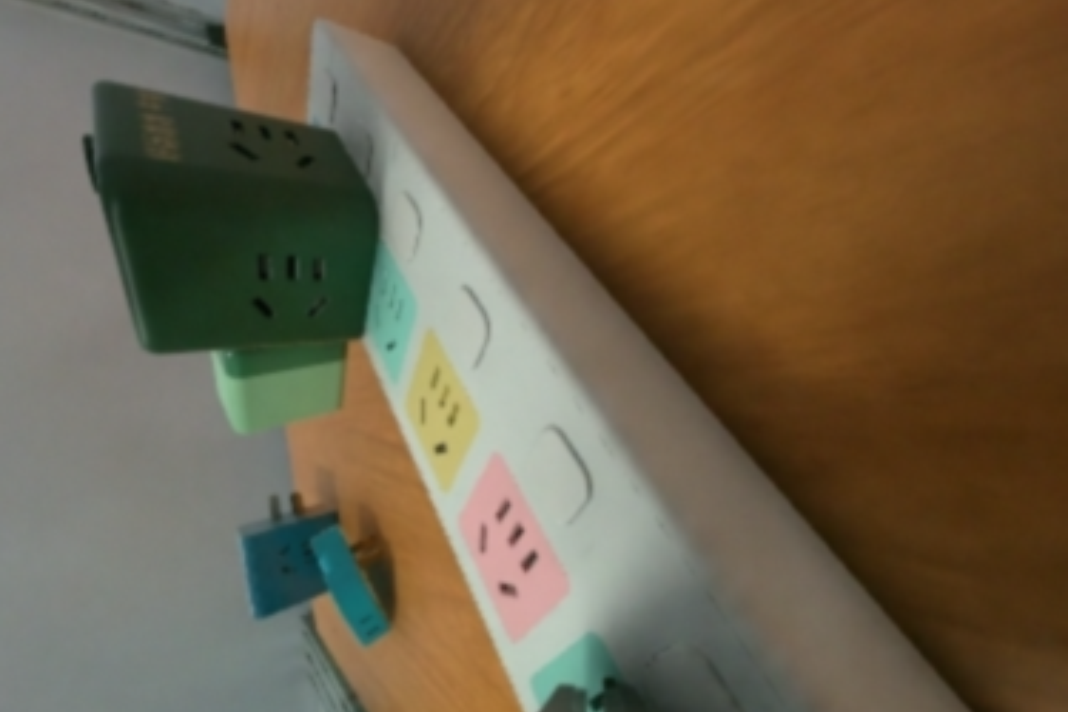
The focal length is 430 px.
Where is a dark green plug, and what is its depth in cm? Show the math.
Pixel: (283, 252)
Opposite edges: (225, 105), (242, 346)
Size in pixels = sqrt((242 - 225)^2 + (346 - 105)^2) = 242 px
Physical size: about 7.0 cm
Depth = focal length * physical size / size in pixels = 430 * 7.0 / 242 = 12.4 cm
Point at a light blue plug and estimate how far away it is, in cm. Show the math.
Pixel: (337, 568)
Opposite edges: (337, 524), (382, 634)
Size in pixels = sqrt((382 - 337)^2 + (634 - 524)^2) = 119 px
Physical size: about 7.1 cm
Depth = focal length * physical size / size in pixels = 430 * 7.1 / 119 = 25.7 cm
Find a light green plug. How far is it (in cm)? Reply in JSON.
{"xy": [303, 385], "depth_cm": 16.5}
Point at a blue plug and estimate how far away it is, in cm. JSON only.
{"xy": [291, 562], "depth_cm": 31.5}
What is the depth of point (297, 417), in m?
0.174
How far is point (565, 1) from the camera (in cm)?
10.7
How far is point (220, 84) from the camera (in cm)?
53.4
